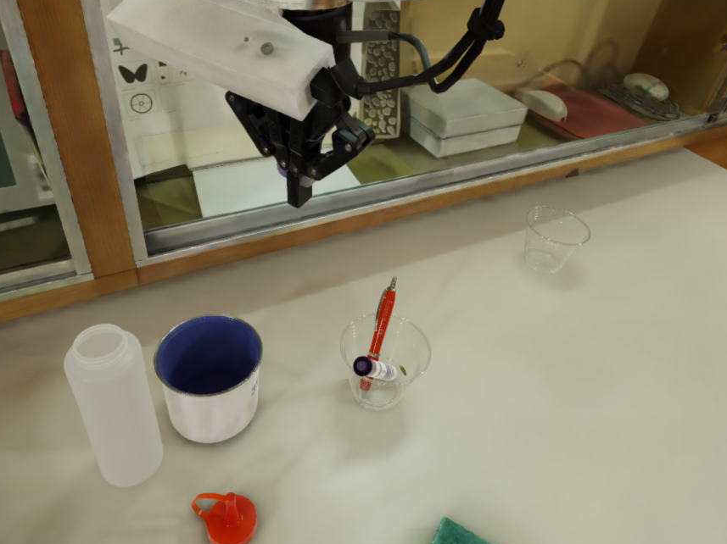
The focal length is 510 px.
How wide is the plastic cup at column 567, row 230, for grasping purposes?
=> ~8.5 cm
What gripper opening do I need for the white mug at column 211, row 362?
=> ~8.8 cm
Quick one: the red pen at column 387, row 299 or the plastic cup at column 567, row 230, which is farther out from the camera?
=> The plastic cup
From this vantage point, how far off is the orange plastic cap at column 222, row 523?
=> ~43.4 cm
